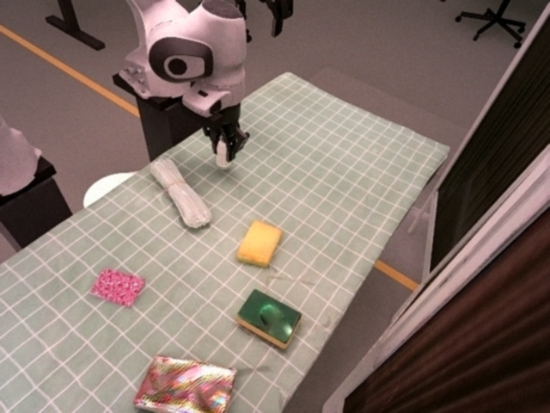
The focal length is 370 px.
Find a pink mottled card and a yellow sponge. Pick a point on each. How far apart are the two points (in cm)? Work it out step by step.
Pink mottled card: pixel (110, 289), depth ≈ 71.1 cm
Yellow sponge: pixel (248, 252), depth ≈ 77.1 cm
Offset across the image ≈ 26.9 cm
Depth offset = 77.1 − 71.1 = 6.0 cm
Total distance = √(offset across the image² + depth offset²) = √(26.9² + 6.0²) = 27.6 cm
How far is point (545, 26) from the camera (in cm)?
104.3
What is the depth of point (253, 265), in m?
0.777
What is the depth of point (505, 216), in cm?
43.4
